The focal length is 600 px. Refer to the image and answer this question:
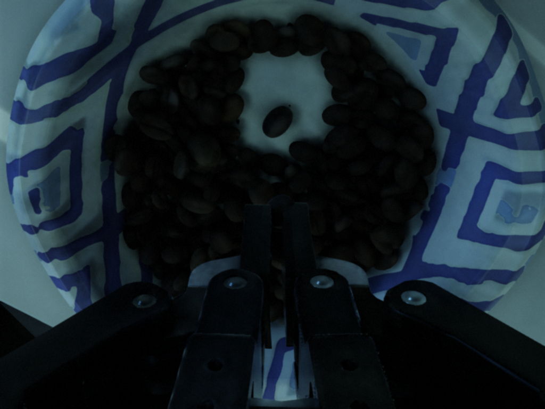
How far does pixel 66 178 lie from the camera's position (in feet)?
0.579

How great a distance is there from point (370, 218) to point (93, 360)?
11.4 cm

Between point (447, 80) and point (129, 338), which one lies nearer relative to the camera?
point (129, 338)

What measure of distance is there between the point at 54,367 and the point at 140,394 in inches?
1.14

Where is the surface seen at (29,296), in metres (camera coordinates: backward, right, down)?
(-0.230, -0.093, 0.035)

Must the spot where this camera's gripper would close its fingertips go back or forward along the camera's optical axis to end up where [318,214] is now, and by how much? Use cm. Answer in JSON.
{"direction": "forward", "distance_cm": 2.6}

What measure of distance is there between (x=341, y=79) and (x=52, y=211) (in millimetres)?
93

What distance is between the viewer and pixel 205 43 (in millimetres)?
179

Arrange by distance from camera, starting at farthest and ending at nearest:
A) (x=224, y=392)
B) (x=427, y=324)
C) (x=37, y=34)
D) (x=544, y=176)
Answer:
(x=37, y=34), (x=544, y=176), (x=427, y=324), (x=224, y=392)

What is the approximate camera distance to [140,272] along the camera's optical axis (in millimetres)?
203

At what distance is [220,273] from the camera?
13.1 centimetres

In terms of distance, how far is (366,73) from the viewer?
0.189 meters

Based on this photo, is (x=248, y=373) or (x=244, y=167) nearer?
(x=248, y=373)

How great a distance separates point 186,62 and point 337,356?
0.369 ft

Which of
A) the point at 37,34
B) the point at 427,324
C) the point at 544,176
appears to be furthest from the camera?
the point at 37,34

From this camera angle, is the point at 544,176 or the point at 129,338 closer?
the point at 129,338

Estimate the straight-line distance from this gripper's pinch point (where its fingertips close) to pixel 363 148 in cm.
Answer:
4.2

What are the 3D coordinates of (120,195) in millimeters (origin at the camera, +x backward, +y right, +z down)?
(-199, -50, -3)

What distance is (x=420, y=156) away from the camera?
0.617 feet

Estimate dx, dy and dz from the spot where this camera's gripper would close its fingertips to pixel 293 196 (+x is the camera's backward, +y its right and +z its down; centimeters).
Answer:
(-2.5, 0.5, -1.1)

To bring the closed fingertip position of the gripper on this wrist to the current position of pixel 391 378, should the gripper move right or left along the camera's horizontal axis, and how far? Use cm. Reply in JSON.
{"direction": "right", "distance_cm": 2.4}

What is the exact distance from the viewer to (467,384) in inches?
4.78

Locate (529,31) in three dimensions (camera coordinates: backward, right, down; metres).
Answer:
(-0.184, 0.078, -0.053)

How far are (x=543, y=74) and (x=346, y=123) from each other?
0.063 meters

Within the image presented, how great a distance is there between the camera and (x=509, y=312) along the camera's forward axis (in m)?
0.234

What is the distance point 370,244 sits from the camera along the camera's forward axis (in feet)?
0.674

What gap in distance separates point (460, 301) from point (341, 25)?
0.095 meters
